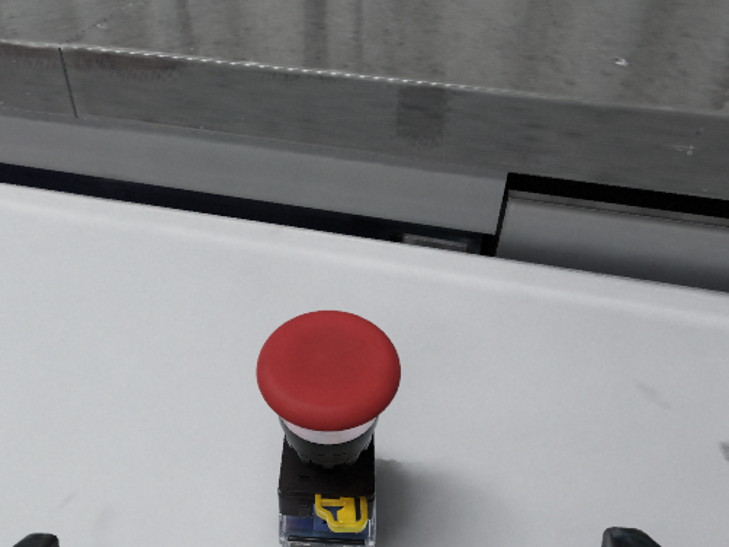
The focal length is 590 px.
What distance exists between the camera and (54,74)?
0.896 feet

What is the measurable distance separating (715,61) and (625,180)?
76 mm

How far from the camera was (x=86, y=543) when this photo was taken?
19.7 centimetres

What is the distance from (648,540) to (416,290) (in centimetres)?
20.6

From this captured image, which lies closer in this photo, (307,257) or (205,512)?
(205,512)

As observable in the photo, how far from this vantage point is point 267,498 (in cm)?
21.1

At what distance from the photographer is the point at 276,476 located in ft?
0.712

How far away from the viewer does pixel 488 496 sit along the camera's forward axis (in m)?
0.217

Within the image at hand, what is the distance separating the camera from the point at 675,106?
234 millimetres

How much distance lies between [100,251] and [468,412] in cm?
19.4

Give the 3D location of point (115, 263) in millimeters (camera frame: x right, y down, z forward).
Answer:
(-126, -6, 292)

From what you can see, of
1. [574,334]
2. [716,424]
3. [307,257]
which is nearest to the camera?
[716,424]

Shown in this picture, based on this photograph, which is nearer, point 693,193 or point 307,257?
point 693,193

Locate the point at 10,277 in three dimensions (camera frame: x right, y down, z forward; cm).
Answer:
(-17.3, 0.1, 28.1)

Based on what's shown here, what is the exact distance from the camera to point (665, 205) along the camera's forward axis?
683 mm

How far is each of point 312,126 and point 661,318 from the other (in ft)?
0.586

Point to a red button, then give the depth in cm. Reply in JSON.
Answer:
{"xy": [328, 417], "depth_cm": 14.7}

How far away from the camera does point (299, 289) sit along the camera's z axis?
0.285m
